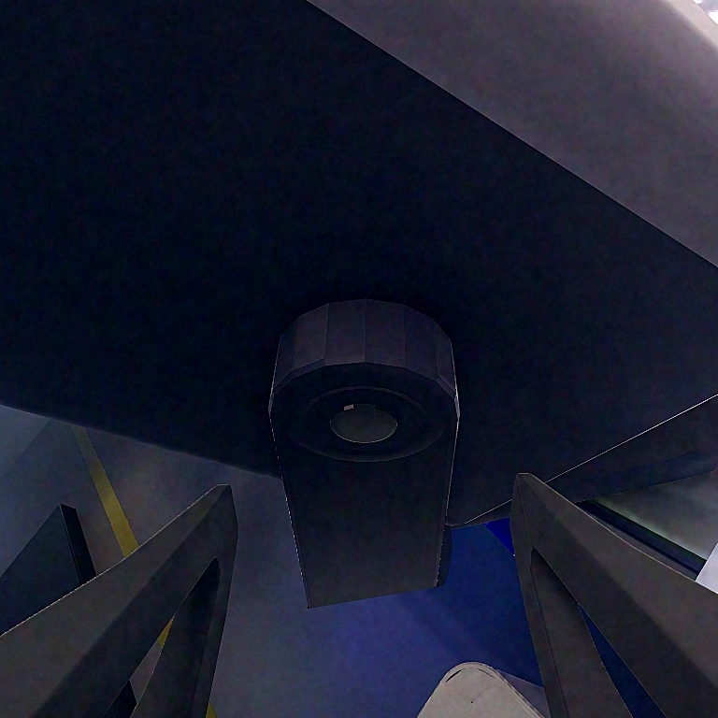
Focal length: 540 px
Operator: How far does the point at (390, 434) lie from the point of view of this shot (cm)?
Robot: 8.9 centimeters
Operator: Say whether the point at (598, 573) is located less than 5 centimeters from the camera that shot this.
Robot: no
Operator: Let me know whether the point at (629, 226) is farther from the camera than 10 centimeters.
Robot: no
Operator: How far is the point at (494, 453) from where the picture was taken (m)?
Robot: 0.124 meters
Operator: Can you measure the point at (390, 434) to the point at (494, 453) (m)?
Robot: 0.045 meters
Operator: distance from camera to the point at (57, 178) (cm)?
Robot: 7.1 centimeters
